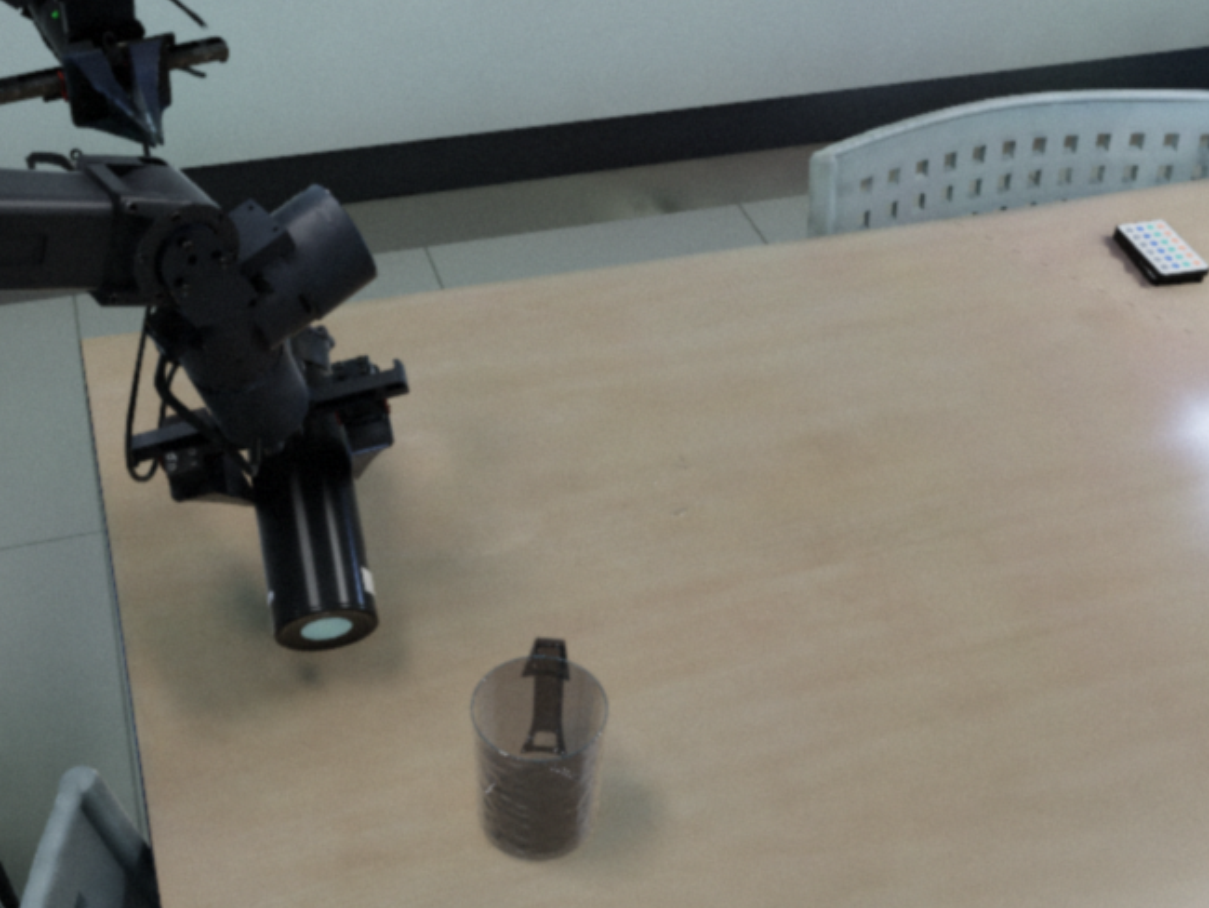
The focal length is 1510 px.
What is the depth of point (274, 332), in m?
0.817
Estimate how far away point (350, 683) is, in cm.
98.0
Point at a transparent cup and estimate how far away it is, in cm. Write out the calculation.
Pixel: (529, 713)
Edge pixels: (539, 636), (539, 861)
Apparent size = 861 - 636 = 225 px
Real size: about 13.0 cm
Depth = focal length * real size / apparent size = 1510 * 13.0 / 225 = 87.2 cm
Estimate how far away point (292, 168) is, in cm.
268.5
